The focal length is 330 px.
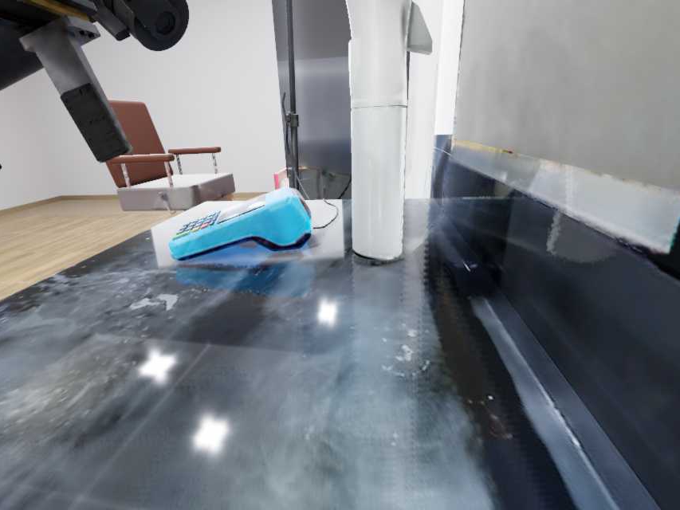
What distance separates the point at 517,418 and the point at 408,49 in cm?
30.8

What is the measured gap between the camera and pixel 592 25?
167 mm

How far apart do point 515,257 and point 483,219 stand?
0.282ft

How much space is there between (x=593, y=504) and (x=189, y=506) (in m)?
0.158

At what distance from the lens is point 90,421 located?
0.170m

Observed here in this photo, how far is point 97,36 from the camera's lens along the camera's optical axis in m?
0.220

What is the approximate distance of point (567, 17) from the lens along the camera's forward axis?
18.8cm

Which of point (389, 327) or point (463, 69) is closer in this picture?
point (389, 327)

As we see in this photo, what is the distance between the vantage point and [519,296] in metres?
0.254

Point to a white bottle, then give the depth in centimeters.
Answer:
(371, 226), 34.0 centimeters

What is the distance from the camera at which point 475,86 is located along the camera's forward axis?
0.358 m

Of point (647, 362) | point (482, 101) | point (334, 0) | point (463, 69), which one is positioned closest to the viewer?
point (647, 362)

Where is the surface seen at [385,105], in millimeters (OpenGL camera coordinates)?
(39, 131, -295)

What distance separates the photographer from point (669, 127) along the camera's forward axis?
12.4cm

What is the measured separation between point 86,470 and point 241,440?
0.224 feet

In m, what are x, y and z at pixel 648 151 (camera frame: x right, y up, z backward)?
(0.119, 0.040, -0.133)

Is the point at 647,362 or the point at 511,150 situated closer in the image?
the point at 647,362

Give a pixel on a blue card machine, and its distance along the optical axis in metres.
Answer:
(284, 214), 0.375 metres

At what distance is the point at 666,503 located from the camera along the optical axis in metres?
0.127
